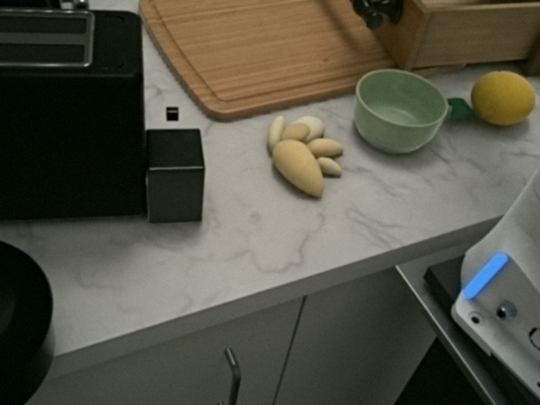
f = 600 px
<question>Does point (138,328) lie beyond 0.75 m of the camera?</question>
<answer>Nope.</answer>
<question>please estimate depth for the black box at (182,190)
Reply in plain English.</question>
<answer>Looking through the camera, the black box at (182,190) is about 0.59 m away.</answer>
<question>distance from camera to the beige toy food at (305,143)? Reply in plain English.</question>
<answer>The scene depth at the beige toy food at (305,143) is 0.72 m.</answer>
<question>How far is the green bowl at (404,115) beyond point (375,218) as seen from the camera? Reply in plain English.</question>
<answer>How much farther the green bowl at (404,115) is than point (375,218) from the camera: 0.13 m.</answer>
